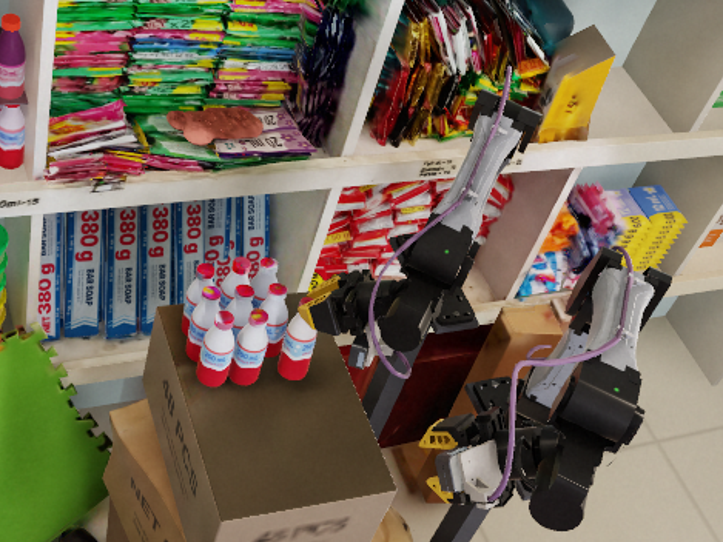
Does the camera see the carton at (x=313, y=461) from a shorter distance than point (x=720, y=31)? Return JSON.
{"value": true}
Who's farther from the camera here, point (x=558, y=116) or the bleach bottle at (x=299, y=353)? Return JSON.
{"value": "point (x=558, y=116)"}
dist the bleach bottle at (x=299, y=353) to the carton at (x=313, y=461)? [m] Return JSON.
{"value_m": 0.16}
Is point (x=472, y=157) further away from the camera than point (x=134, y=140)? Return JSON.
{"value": false}
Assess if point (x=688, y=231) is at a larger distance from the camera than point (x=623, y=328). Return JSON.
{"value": true}
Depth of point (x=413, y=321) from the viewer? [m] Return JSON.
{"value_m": 1.45}
